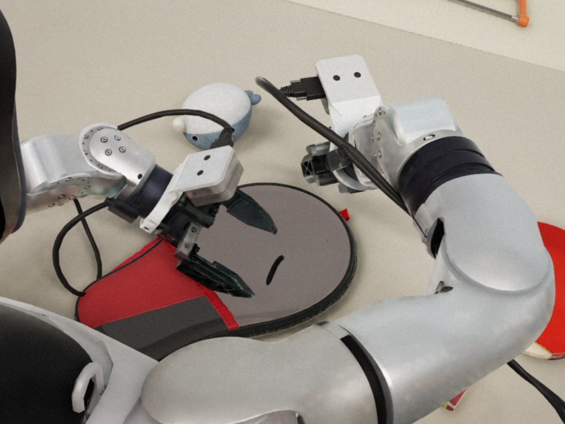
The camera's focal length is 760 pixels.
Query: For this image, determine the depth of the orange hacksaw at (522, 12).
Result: around 106.0 centimeters
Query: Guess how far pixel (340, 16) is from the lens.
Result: around 105.7 centimeters
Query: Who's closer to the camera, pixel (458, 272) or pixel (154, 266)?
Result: pixel (458, 272)
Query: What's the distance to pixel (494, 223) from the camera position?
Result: around 44.0 centimeters
